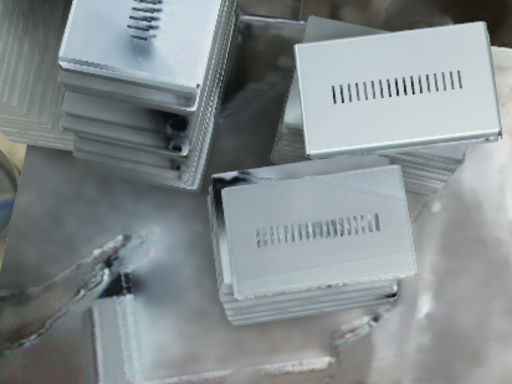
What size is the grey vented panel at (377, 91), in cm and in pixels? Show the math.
Real span ≈ 17.4 cm
Endpoints: (299, 101), (494, 78)
Apparent span = √((494 − 299)² + (101 − 78)²) = 196 px
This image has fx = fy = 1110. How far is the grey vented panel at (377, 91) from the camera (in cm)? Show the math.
Distance from the camera = focal length × real span / apparent span = 1110 × 17.4 / 196 = 98.5 cm
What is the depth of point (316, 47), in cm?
99.4
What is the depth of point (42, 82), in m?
1.052
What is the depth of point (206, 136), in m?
1.084
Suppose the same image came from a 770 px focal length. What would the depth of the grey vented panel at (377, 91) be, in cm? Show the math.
Distance from the camera = focal length × real span / apparent span = 770 × 17.4 / 196 = 68.4 cm
